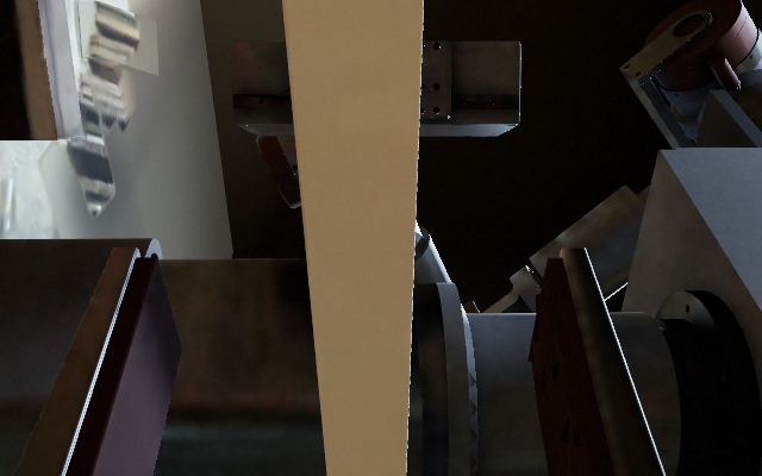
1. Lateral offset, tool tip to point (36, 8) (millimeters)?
left 179
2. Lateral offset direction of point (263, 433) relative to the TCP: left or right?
left
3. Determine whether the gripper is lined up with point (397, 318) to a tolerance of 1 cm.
Nope
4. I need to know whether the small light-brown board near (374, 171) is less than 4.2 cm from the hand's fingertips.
Yep
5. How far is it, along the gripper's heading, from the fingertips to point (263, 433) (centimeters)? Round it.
12
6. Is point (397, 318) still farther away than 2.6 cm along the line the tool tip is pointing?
Nope
